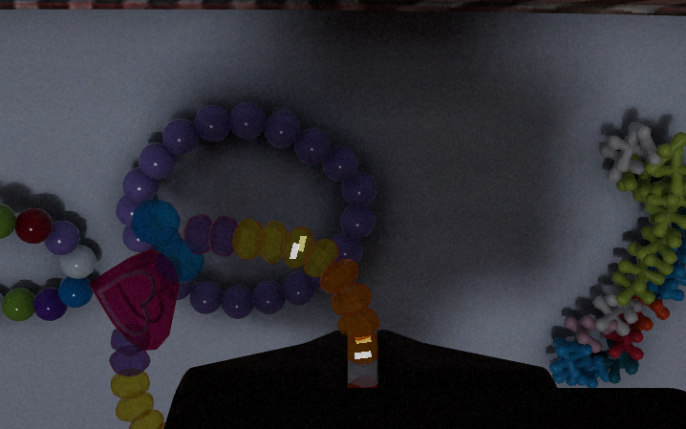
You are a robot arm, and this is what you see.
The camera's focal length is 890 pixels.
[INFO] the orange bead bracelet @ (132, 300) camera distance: 19.2 centimeters
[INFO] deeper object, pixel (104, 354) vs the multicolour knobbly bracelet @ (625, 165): pixel (104, 354)
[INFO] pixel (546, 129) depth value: 24.2 centimeters
